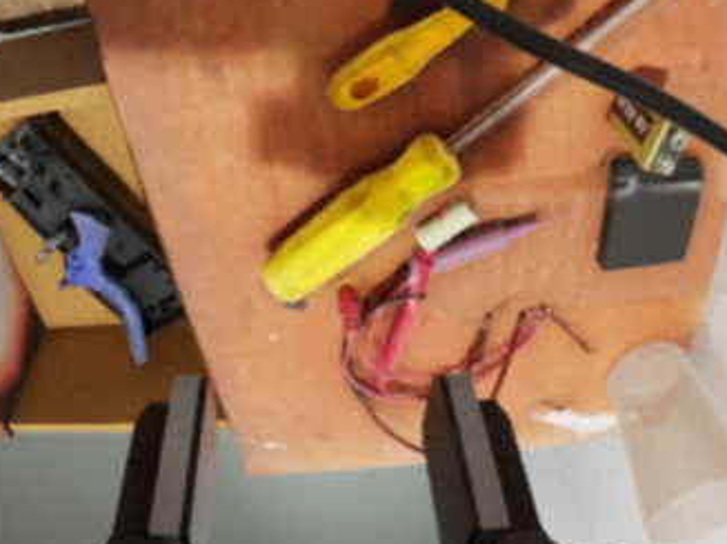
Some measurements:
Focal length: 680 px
> Would a 40 cm advance of the TCP along its approach vector fall short of the flat black box?
No.
> How far in the gripper's pointing direction does the power cord lie beyond the fingertips?
3.1 cm.
> Q: how far are the fingertips from the large yellow screwdriver located at (x=283, y=274)?
18.1 cm.
> Quick one: lateral offset from the jaws to the flat black box?
Right 17.0 cm.
> Is the drinking cup less than 10 cm from the gripper's fingertips?
No.
> Follow the gripper's pointing line: does it get within 5 cm of the power cord?
No.
